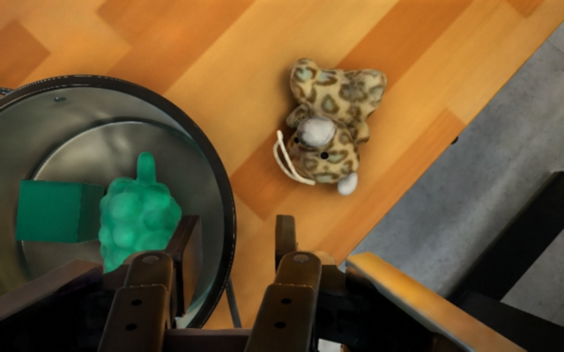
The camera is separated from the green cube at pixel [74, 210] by 0.223 metres.
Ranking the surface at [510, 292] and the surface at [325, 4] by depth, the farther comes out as the surface at [510, 292].
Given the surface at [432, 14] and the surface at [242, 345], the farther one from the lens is the surface at [432, 14].
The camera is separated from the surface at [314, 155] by 0.230 metres.
